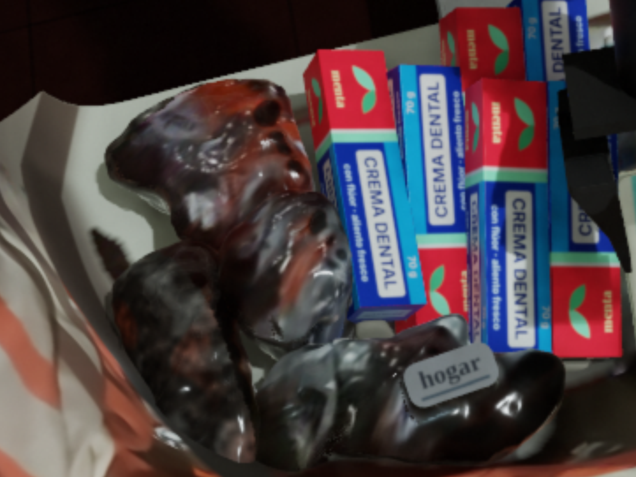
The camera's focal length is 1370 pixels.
Query: What depth does the camera see the toothpaste carton at pixel (490, 182) at?
Result: 68.8 centimetres
Query: distance camera point (224, 192)
Result: 71.4 centimetres
Query: So how far away from us is point (473, 310) in this picture?
Result: 69.9 centimetres
Query: Point (314, 338) is how far from point (388, 446)?
Result: 6.8 centimetres
